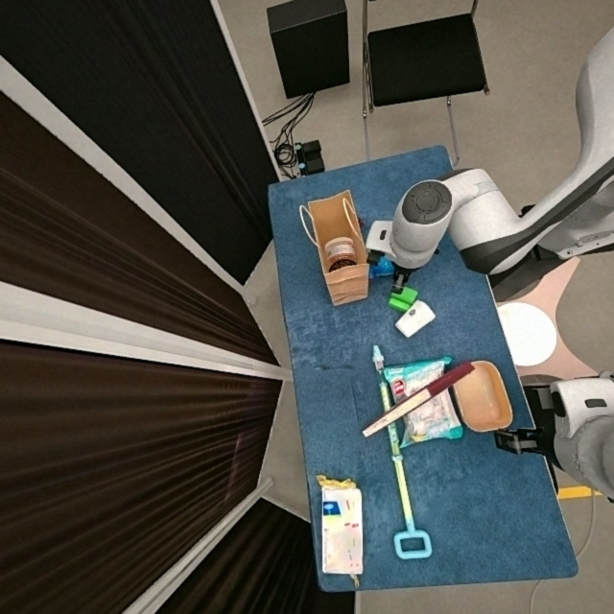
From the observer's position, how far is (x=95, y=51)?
638 millimetres

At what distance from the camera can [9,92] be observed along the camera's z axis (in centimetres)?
54.5

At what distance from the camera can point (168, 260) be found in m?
0.856

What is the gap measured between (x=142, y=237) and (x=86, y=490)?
53.8cm

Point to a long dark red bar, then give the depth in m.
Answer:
[406,403], 0.828 m

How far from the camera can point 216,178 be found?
110.2 centimetres

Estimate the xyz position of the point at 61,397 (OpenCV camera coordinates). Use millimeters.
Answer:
(-307, 113, 398)

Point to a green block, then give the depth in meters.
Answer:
(397, 299), 0.923 meters

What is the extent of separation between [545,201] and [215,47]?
91.3 centimetres

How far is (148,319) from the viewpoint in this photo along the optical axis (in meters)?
0.575

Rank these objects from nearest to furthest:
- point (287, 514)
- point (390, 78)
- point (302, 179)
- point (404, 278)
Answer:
point (404, 278) < point (302, 179) < point (287, 514) < point (390, 78)

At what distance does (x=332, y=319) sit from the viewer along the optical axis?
974mm

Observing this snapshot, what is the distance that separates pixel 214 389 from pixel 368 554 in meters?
0.572

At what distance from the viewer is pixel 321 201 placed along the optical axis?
0.792 metres

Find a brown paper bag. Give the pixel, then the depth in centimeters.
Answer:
(331, 217), 86.7 centimeters

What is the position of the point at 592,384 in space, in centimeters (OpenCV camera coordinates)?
(35.3, 9.6, 39.4)

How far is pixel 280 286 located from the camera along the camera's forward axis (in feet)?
3.380

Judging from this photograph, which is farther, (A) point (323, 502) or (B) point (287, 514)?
(B) point (287, 514)

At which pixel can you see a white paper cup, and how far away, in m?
[420,318], 0.871 m

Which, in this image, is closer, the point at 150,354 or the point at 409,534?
the point at 150,354

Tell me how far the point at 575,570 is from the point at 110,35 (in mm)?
1542

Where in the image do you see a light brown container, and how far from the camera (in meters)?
(481, 411), 0.841 meters
